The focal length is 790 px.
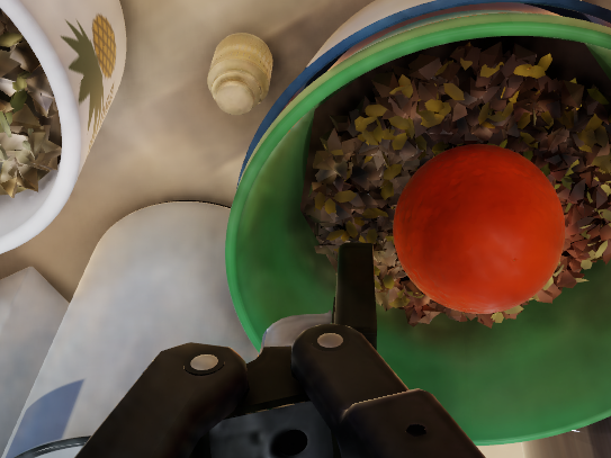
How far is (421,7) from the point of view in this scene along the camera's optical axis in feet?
0.520

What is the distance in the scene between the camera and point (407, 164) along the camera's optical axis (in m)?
0.202

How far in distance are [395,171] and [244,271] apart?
4.7cm

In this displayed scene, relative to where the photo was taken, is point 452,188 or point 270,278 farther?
point 270,278

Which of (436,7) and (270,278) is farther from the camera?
(270,278)

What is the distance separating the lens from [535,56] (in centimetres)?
17.8

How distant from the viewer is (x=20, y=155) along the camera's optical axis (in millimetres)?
191

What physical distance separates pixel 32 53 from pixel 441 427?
127 millimetres

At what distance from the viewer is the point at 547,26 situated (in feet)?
0.467

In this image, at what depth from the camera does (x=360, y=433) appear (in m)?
0.093

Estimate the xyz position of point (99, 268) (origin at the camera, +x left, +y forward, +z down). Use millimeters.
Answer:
(58, 228, 11)

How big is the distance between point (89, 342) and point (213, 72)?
74mm

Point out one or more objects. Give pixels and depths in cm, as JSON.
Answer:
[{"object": "tan cylinder", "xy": [240, 54], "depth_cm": 20.4}]

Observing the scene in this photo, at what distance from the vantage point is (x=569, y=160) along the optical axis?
0.641 ft

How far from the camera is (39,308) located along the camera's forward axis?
0.258 metres

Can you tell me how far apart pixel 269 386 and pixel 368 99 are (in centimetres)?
9.8

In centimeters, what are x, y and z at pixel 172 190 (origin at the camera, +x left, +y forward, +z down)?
(4.0, 24.5, -1.1)
